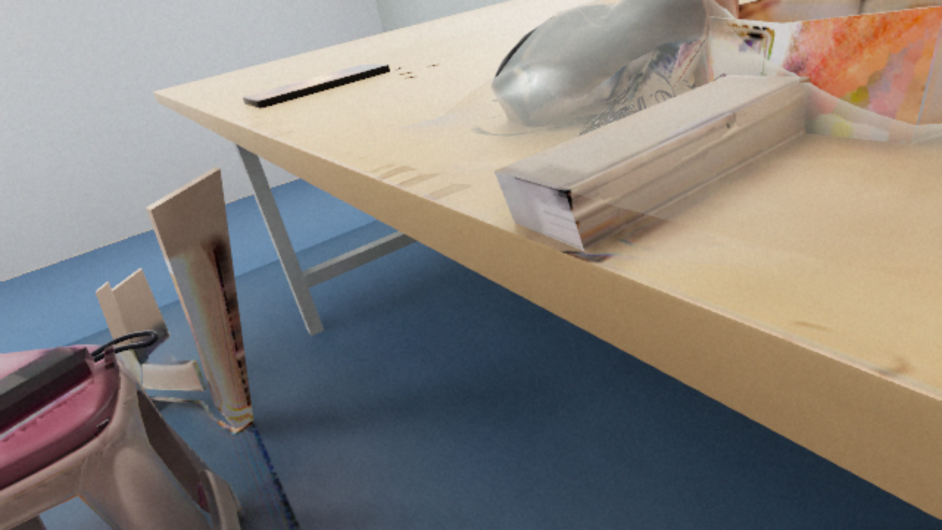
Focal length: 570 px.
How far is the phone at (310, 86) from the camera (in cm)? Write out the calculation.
Actual size: about 17.7 cm
Edge pixels: (245, 104), (388, 65)
Apparent size = sqrt((388 - 245)^2 + (104 - 65)^2) = 148 px
Distance = focal length * actual size / apparent size = 570 * 17.7 / 148 = 68.2 cm
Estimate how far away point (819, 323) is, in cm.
11.8
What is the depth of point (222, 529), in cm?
87.5
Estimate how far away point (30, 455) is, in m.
0.650
